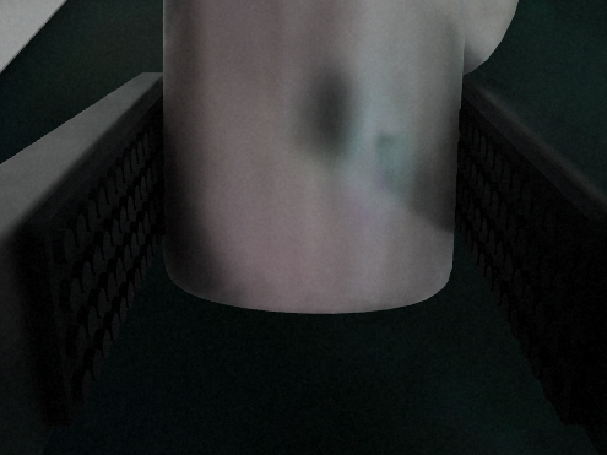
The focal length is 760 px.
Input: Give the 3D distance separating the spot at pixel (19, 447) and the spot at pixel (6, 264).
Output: Around 0.015 m.
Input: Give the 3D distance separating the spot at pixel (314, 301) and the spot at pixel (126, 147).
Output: Around 0.031 m.
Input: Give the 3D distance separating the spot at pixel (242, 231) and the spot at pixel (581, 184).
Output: Around 0.044 m.
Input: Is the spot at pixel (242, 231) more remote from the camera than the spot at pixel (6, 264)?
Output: Yes.
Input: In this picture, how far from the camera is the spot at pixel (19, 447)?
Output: Around 0.062 m.
